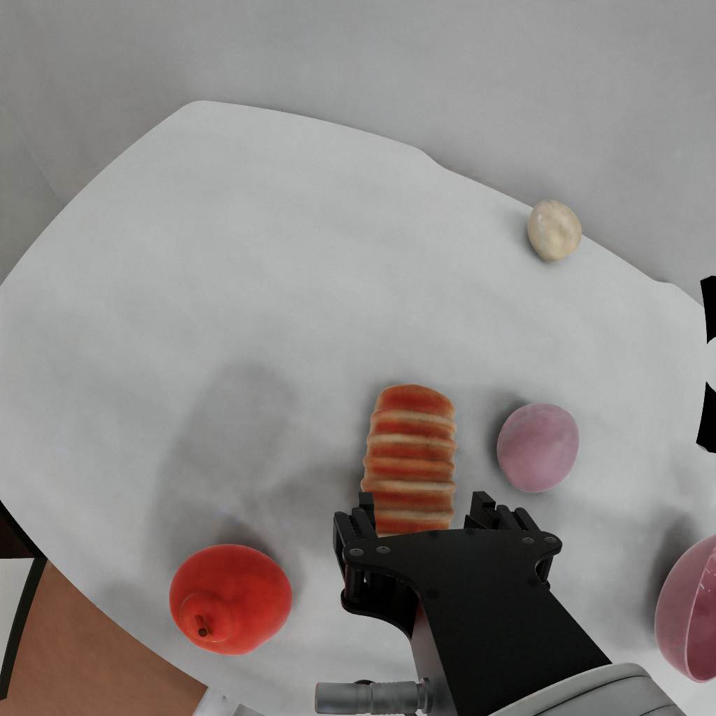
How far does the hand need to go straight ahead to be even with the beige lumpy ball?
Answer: 0.117 m
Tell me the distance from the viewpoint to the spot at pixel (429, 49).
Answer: 0.288 m
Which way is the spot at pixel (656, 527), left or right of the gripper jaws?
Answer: Right
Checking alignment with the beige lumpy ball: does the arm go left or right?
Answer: Right
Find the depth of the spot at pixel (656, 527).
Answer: 0.238 m
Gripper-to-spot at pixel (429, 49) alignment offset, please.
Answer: Right 0.045 m, up 0.419 m
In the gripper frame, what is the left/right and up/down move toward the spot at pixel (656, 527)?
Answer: Right 0.253 m, down 0.079 m
